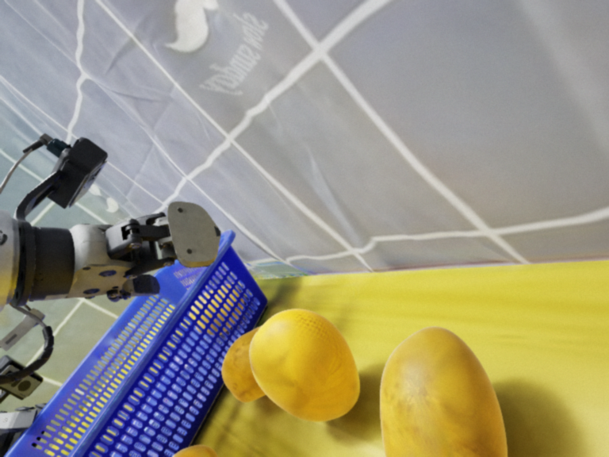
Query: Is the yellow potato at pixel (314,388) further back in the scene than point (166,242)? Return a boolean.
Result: false
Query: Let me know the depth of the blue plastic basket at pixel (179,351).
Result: 0.604 m
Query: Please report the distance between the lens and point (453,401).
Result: 0.161 m
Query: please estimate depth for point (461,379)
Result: 0.166 m
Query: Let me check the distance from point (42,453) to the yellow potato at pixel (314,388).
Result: 0.447 m
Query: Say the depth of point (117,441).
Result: 0.340 m
